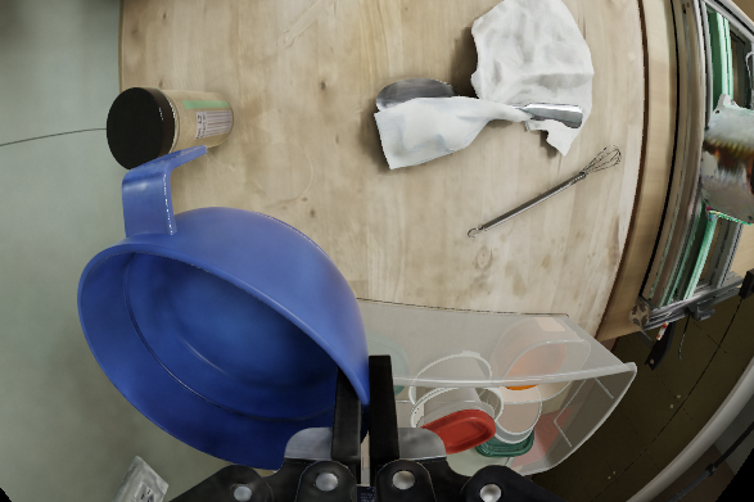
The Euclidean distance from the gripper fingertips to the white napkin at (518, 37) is 261 millimeters.
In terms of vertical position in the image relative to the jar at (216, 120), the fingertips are further down.
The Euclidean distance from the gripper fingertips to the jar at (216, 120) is 197 millimeters.
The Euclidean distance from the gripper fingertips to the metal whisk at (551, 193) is 233 millimeters.
